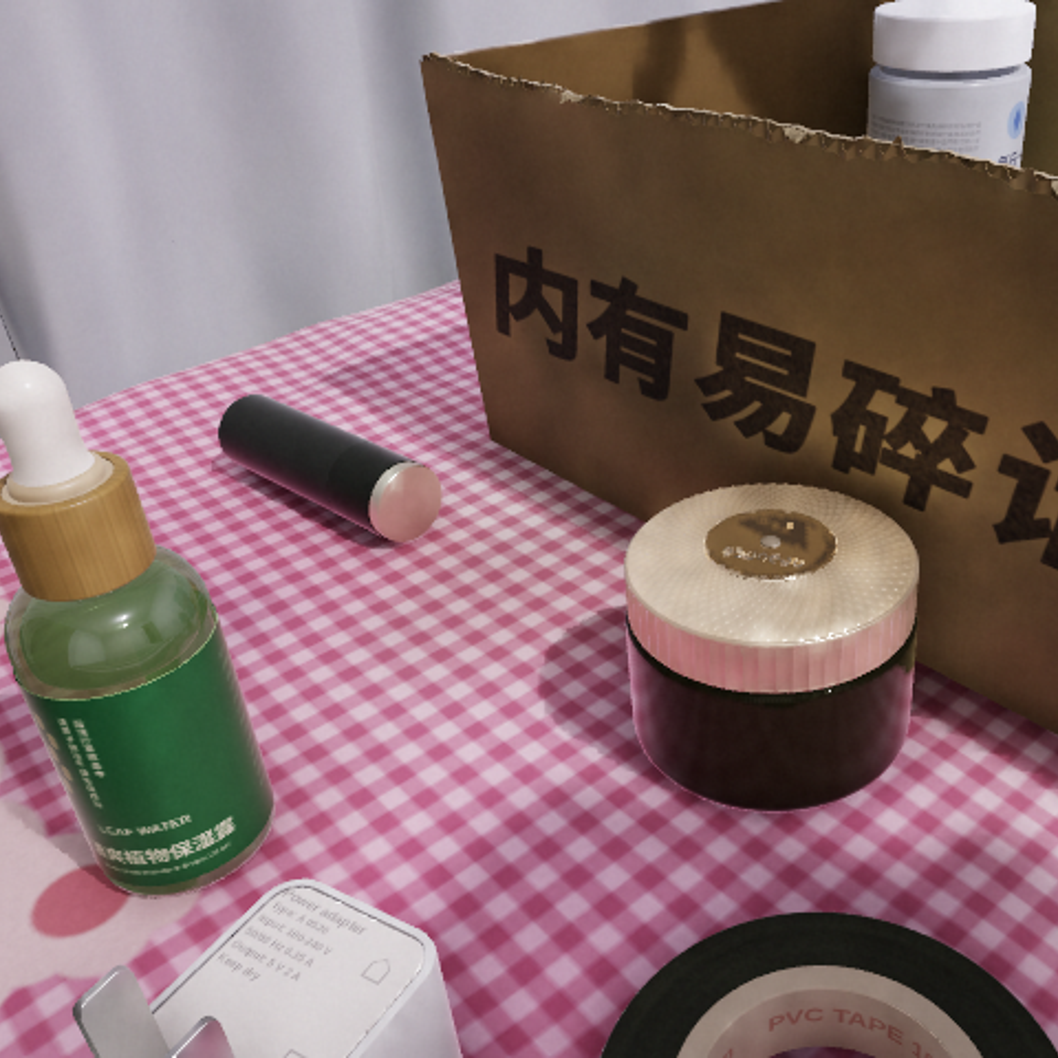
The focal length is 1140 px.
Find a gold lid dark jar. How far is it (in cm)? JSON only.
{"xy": [858, 739], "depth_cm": 20.1}
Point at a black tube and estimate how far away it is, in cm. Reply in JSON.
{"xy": [382, 505], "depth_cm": 28.1}
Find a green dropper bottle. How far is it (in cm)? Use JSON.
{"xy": [162, 697], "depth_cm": 17.7}
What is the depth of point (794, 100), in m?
0.373
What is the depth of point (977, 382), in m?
0.198
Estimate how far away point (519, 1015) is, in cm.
17.4
